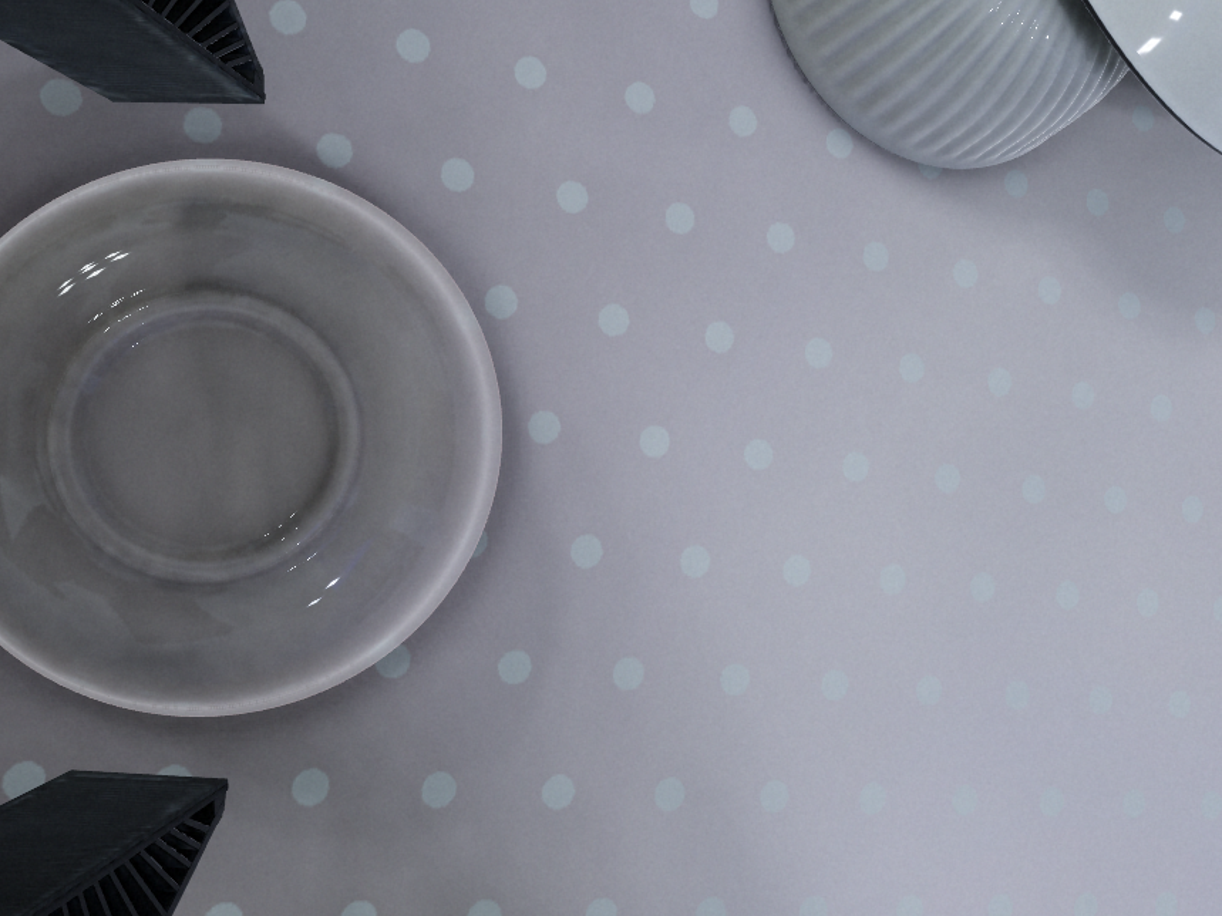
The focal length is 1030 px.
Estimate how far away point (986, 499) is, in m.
0.309
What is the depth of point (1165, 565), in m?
0.328
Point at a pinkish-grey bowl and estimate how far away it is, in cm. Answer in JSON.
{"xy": [216, 330], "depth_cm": 18.1}
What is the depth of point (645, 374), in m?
0.279
